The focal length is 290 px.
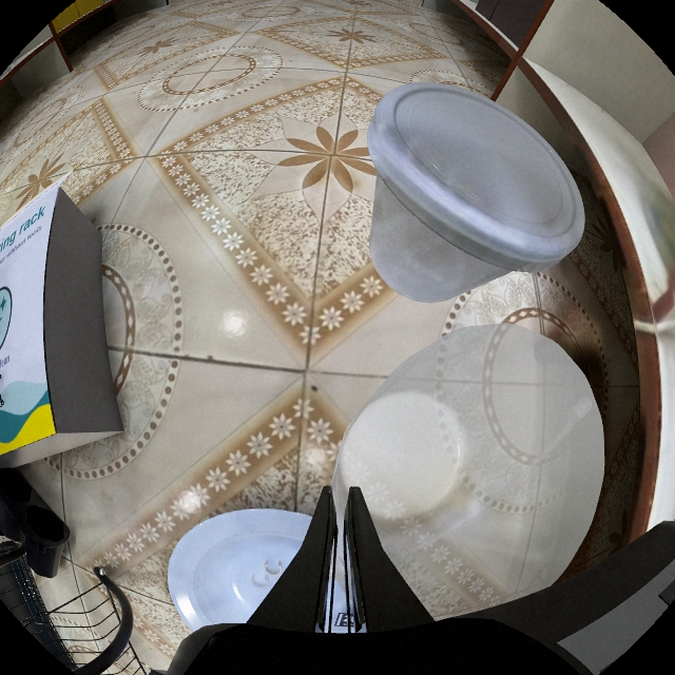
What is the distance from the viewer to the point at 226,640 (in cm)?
0.9

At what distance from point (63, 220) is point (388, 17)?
114.6 centimetres

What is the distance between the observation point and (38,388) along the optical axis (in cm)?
13.5

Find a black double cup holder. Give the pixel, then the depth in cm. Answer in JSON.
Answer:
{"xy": [65, 529], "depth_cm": 17.9}

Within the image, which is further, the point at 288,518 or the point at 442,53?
the point at 442,53

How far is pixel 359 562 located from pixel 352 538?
0.010 meters

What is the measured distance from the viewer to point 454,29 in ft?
2.034

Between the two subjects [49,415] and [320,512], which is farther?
[49,415]

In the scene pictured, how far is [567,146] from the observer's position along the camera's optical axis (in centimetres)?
37.4

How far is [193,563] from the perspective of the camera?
0.589 ft

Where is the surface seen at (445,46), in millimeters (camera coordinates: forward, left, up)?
(521, -320, 860)

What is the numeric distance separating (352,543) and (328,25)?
101.3 centimetres

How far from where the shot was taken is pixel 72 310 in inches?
7.54

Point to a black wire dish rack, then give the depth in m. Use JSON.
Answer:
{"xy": [100, 571], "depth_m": 0.168}

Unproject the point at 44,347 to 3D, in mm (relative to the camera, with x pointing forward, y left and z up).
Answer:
(145, 223, -8)

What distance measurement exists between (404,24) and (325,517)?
1.202 metres

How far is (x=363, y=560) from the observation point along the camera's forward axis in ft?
0.218

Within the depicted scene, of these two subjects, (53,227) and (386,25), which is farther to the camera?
(386,25)

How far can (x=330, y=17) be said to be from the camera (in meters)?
0.513
